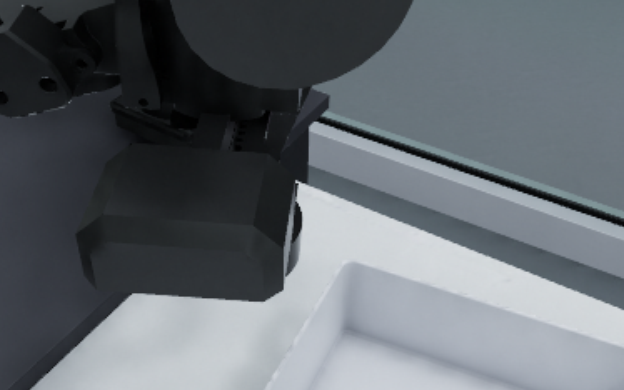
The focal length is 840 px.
Report the depth value at the spot at pixel <541, 210>.
around 1513 millimetres

What's the range from the camera to the spot at pixel <54, 42>?
around 279 millimetres

If I drew a straight line from the spot at pixel <54, 42> to the spot at pixel <201, 307>, how long would it be?
around 211 millimetres

